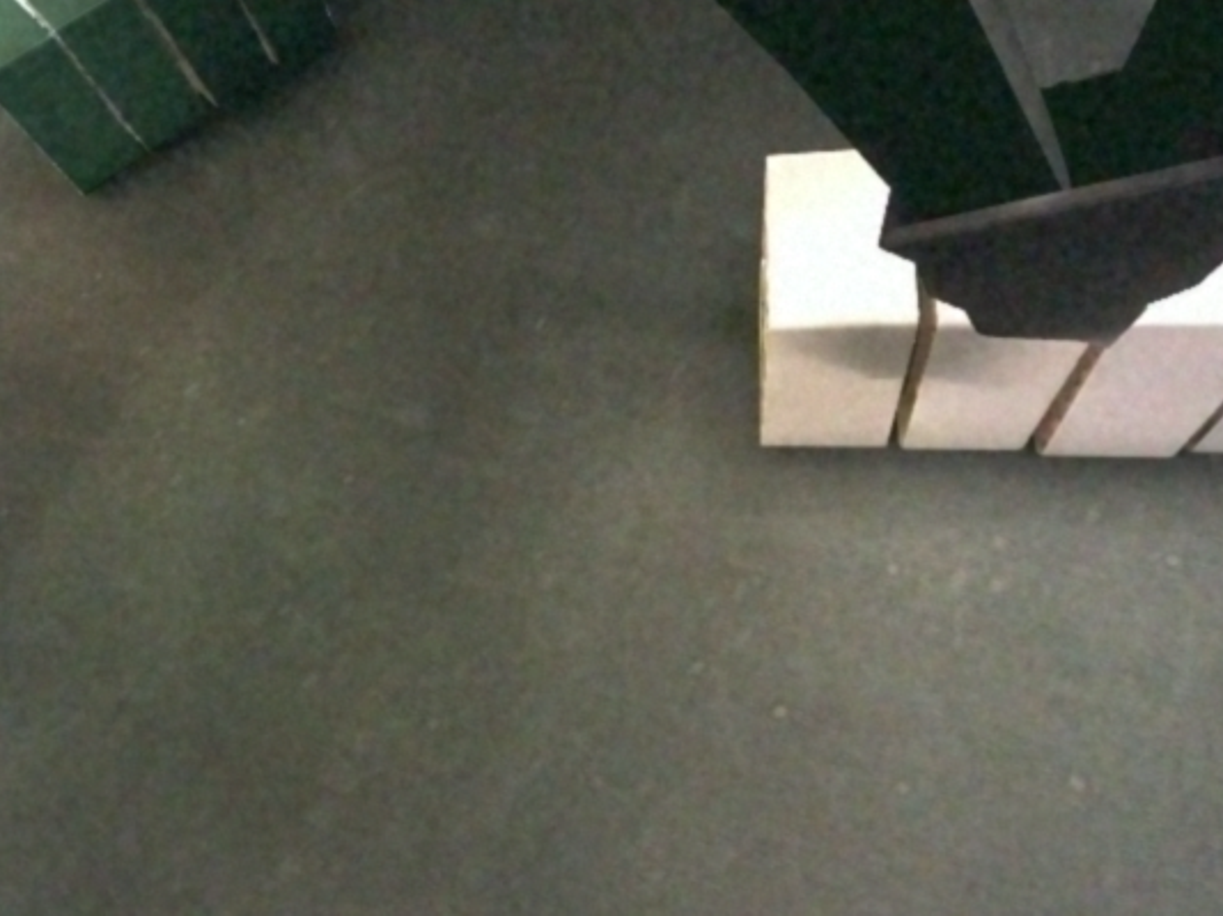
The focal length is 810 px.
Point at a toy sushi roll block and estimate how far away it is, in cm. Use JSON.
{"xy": [818, 331], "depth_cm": 11.6}
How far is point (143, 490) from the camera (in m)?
0.169
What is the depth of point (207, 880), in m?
0.127
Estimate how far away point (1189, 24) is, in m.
0.047
